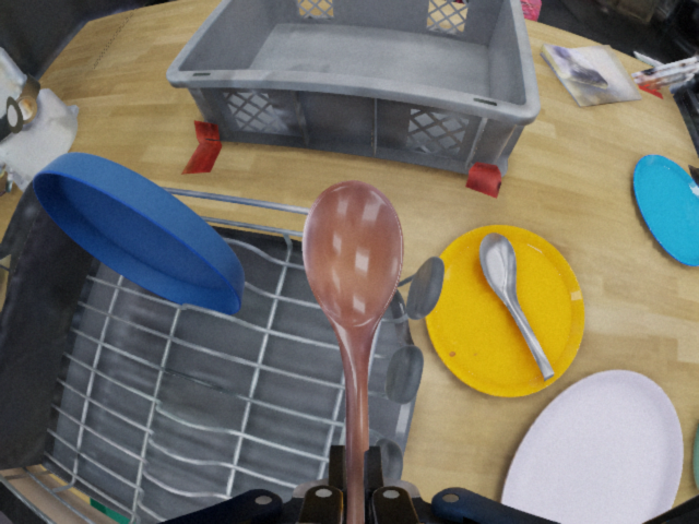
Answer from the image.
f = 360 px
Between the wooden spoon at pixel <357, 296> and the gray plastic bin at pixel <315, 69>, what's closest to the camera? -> The wooden spoon is closest.
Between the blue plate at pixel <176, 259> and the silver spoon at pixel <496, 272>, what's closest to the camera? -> The blue plate is closest.
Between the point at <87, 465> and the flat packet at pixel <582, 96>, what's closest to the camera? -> The point at <87, 465> is closest.
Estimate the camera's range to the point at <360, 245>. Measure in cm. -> The camera is 16.1 cm from the point at <360, 245>.
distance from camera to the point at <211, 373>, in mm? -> It's roughly 307 mm from the lens.
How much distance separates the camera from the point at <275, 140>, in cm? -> Maybe 41.4 cm.
